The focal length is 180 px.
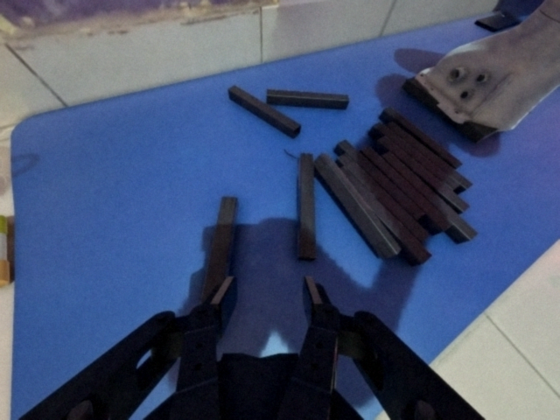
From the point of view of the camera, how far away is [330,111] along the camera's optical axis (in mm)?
379

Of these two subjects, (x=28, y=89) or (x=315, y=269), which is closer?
(x=315, y=269)

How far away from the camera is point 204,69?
399 millimetres

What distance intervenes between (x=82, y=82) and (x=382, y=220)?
55.8cm

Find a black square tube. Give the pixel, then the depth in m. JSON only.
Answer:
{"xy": [288, 94], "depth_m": 0.361}

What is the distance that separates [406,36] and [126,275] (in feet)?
3.038

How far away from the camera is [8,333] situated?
19.1cm

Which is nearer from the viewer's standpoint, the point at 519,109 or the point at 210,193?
the point at 210,193

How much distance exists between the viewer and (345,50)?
1.652 feet

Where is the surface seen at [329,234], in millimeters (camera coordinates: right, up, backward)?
(70, -35, -256)

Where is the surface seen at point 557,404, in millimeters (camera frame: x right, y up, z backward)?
(295, -207, -192)

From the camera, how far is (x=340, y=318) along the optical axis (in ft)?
0.325

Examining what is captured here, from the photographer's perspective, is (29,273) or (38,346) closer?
(38,346)

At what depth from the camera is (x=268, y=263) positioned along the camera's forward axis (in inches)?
9.18

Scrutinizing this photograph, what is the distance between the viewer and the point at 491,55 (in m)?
0.316

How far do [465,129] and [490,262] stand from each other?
0.274 metres

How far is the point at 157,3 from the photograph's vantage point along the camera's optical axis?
30.1cm

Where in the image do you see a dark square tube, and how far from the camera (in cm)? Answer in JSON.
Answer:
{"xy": [226, 231], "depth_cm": 22.7}

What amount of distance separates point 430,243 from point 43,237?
520 mm
